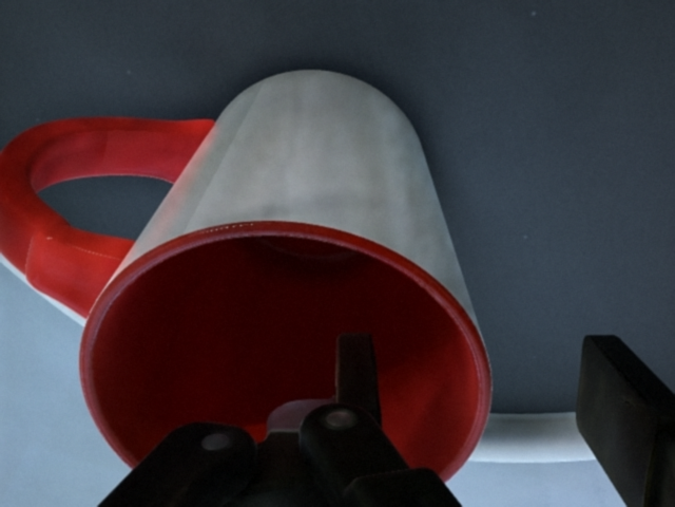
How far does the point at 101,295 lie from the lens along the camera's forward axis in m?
0.160

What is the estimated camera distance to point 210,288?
0.795 feet

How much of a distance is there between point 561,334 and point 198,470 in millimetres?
214

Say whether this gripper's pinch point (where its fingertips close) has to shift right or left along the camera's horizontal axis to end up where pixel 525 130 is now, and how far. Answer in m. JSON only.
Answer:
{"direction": "right", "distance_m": 0.031}

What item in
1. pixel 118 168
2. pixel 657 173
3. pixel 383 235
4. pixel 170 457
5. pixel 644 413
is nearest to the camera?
pixel 170 457

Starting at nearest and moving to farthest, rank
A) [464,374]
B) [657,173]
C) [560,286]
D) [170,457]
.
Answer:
[170,457], [464,374], [657,173], [560,286]

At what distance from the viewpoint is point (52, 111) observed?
0.842ft

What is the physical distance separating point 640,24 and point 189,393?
0.167 m

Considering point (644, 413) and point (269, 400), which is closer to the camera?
point (644, 413)

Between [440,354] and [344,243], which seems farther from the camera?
[440,354]

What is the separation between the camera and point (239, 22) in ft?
0.784

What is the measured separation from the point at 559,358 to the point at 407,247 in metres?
0.167

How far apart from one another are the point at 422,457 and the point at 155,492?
10.1cm

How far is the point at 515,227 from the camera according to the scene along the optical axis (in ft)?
0.896

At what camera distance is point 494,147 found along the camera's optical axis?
258 millimetres

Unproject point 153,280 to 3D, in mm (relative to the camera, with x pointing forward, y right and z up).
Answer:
(208, -48, -7)

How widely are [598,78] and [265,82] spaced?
0.334ft

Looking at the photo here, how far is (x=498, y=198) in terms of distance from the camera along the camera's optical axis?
26.7 centimetres

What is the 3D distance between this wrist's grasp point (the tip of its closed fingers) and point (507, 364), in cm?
14.0

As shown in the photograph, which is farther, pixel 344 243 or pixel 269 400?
pixel 269 400

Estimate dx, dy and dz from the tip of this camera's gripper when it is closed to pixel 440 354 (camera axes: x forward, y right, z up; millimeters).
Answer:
(34, -2, 0)

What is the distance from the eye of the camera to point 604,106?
0.249m

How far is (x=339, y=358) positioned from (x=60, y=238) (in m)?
0.069

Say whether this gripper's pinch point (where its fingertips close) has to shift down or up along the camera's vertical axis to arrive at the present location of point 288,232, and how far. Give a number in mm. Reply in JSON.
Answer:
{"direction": "up", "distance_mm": 30}

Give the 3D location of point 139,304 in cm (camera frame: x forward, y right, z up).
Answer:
(19.9, -4.9, -1.3)

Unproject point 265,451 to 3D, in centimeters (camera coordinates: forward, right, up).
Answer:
(12.4, -1.1, -3.1)

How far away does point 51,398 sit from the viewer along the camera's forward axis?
35.6 cm
